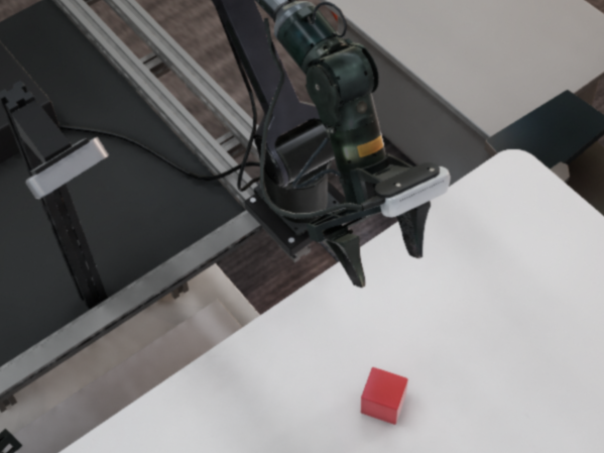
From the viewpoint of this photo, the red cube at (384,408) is 1.37 m away.
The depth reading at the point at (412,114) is 2.30 m.
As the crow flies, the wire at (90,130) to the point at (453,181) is 0.94 m.
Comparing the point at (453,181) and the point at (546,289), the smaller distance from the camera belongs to the point at (546,289).
